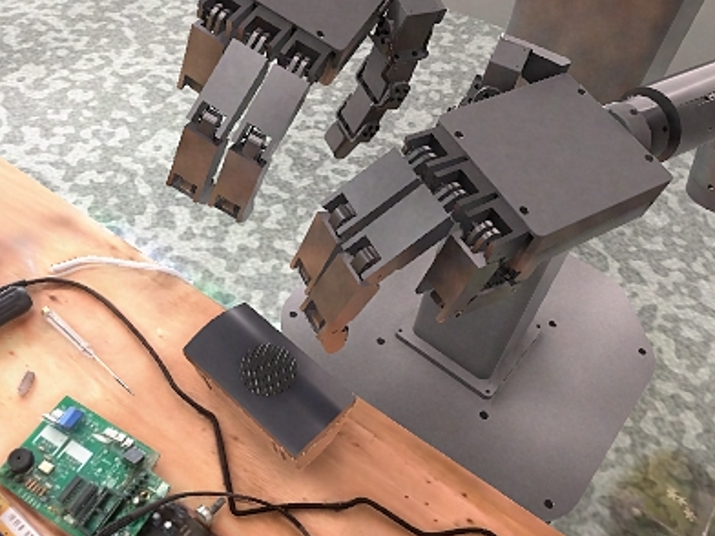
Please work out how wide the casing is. about 7.1 cm
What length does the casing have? about 13.6 cm
